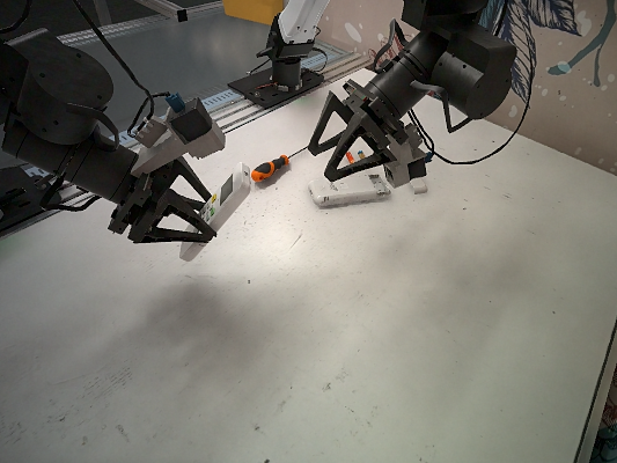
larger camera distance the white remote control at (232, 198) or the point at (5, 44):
The white remote control at (232, 198).
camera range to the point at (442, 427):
40.6cm.
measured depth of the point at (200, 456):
37.9cm.
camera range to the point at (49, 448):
37.9cm.
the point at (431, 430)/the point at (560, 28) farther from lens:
The point at (560, 28).
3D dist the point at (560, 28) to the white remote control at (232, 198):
75.8cm.
